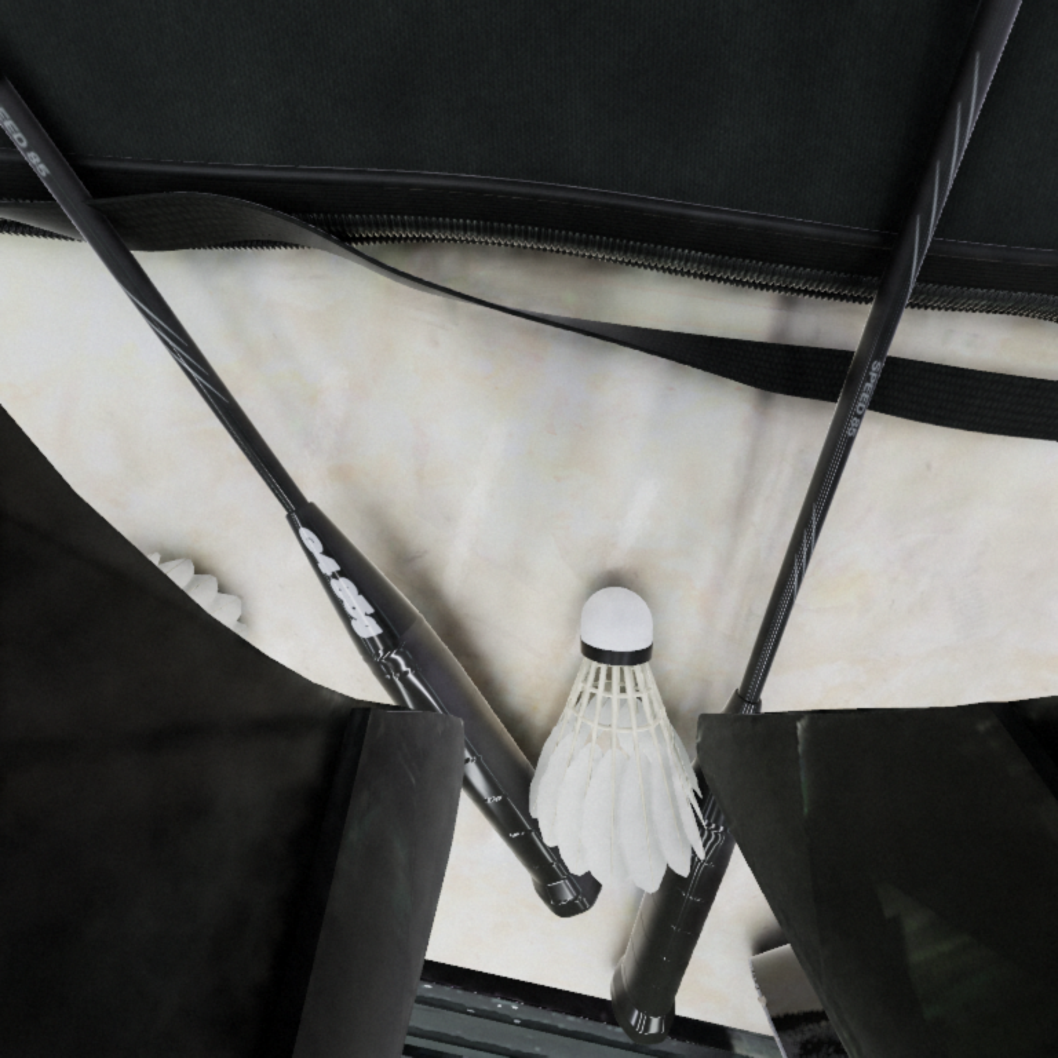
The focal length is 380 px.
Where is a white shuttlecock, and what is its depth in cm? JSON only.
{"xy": [587, 791], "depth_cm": 12.6}
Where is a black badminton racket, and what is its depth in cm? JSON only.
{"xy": [492, 752], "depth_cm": 14.3}
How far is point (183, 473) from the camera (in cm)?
14.4
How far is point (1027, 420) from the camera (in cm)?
13.4
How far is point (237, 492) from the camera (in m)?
0.15
